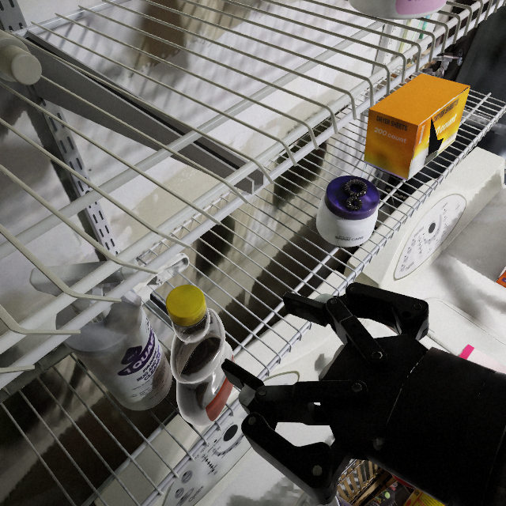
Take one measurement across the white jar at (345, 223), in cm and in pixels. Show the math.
Physical span: about 9.8 cm
Edges: (316, 217), (372, 229)
Apparent span = sqrt((372 - 316)^2 + (229 - 217)^2) = 57 px
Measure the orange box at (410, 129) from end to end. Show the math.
Physical span: about 22.2 cm
Edges: (397, 176), (426, 74)
Apparent span = sqrt((426 - 397)^2 + (176 - 74)^2) = 106 px
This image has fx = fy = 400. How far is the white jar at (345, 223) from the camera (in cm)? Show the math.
Distance = focal length * physical span / apparent span = 400 * 9.8 / 57 = 68.8 cm
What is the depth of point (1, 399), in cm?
53.5
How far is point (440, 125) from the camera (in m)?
0.761
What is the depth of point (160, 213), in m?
0.713
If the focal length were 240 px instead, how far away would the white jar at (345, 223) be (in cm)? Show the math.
Distance = focal length * physical span / apparent span = 240 * 9.8 / 57 = 41.3 cm
